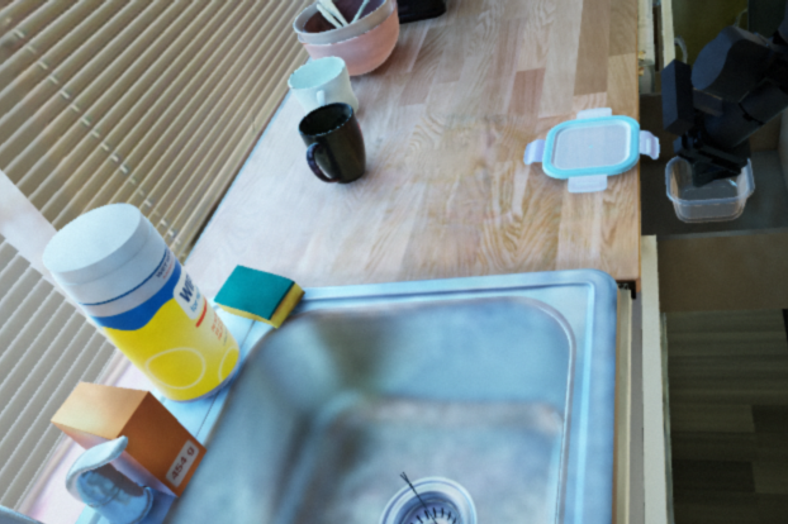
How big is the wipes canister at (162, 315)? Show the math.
Real size ≈ 23.5 cm
Endpoints: (73, 220), (226, 383)
Size in pixels = √((226 − 73)² + (383 − 220)²) = 224 px
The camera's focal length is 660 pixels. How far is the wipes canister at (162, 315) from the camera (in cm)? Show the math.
Depth = focal length × real size ÷ size in pixels = 660 × 23.5 ÷ 224 = 69.2 cm
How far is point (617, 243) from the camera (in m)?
0.777
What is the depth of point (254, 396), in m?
0.795
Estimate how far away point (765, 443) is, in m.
1.516
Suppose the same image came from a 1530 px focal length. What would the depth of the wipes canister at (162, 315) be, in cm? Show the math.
Depth = focal length × real size ÷ size in pixels = 1530 × 23.5 ÷ 224 = 160.5 cm
